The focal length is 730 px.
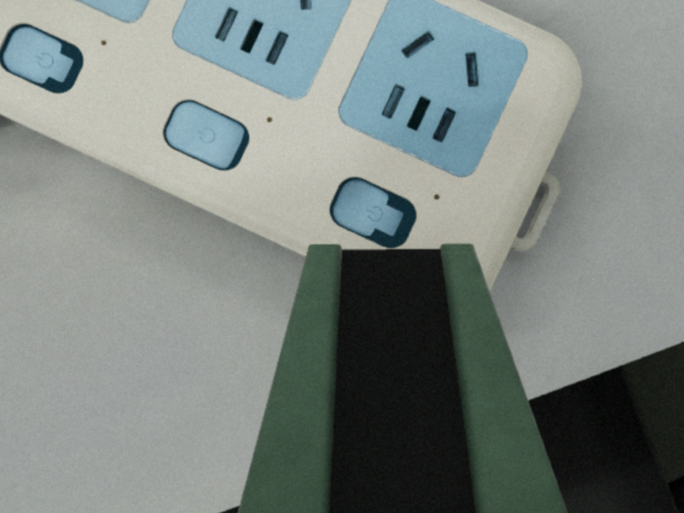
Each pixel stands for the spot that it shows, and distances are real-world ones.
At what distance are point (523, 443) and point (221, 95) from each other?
0.385 ft

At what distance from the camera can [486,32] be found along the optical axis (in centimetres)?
16.2

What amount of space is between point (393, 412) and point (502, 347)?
1.5 centimetres

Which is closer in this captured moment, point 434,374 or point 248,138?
point 434,374

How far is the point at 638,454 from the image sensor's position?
39.1cm

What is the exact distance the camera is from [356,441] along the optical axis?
0.242 feet

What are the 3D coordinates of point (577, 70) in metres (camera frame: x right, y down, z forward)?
(0.053, -0.042, 0.163)

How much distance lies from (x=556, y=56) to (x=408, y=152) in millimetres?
40

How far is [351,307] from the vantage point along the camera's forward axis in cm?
9.0

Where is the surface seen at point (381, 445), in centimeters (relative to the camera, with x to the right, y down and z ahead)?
(0.4, 1.9, 7.3)

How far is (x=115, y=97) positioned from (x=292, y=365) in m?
0.108

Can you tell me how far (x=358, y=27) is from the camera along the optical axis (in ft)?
0.538

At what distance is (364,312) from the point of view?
0.089 m

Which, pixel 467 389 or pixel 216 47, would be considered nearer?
pixel 467 389

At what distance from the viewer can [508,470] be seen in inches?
2.74

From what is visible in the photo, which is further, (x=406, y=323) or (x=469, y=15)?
(x=469, y=15)

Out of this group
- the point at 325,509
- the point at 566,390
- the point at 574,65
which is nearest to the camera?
the point at 325,509

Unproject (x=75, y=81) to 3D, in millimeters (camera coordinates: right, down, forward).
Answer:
(-61, -40, 168)

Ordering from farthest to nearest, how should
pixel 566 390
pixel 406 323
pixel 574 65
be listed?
1. pixel 566 390
2. pixel 574 65
3. pixel 406 323

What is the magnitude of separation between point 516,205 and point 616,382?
26.7 cm

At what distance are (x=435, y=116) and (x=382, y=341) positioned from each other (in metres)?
0.090

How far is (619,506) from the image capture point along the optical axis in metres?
0.386

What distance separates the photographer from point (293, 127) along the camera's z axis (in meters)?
0.165
